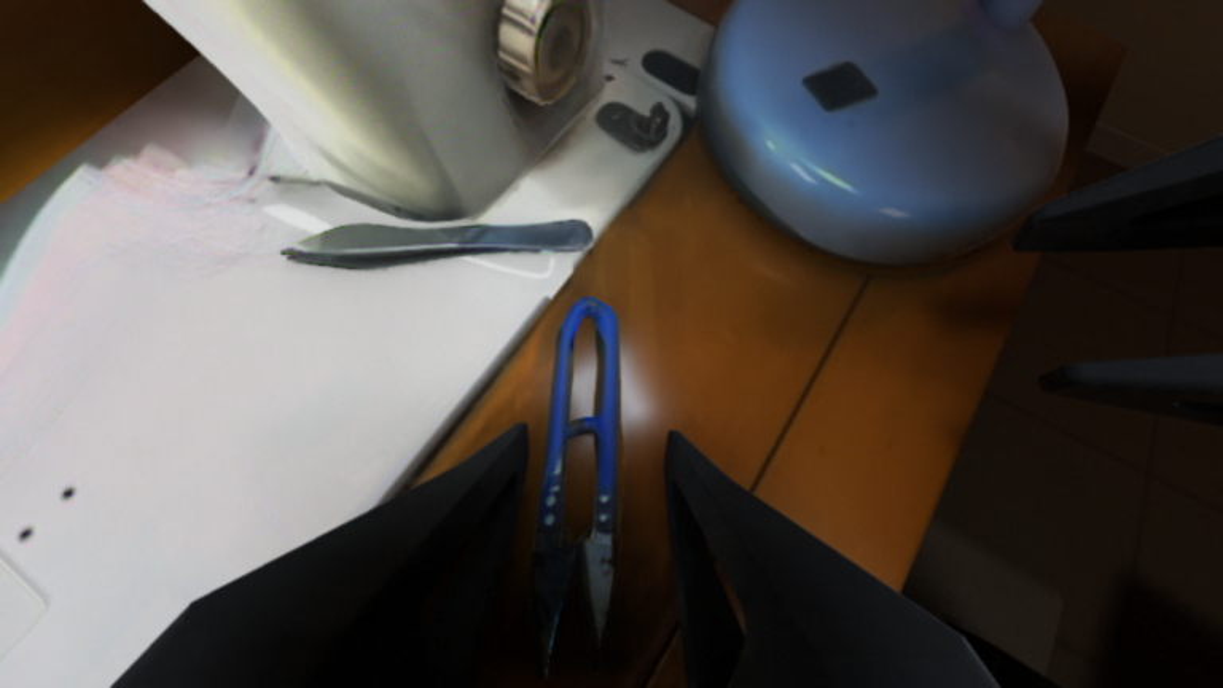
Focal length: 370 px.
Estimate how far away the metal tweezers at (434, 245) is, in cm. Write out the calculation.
Real size ≈ 10.3 cm
Opposite edges: (286, 247), (593, 243)
Size in pixels = √((593 − 286)² + (247 − 243)²) = 307 px
Distance from the camera = focal length × real size ÷ size in pixels = 370 × 10.3 ÷ 307 = 12.4 cm
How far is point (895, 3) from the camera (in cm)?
13.7
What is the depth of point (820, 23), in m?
0.135
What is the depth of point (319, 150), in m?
0.121
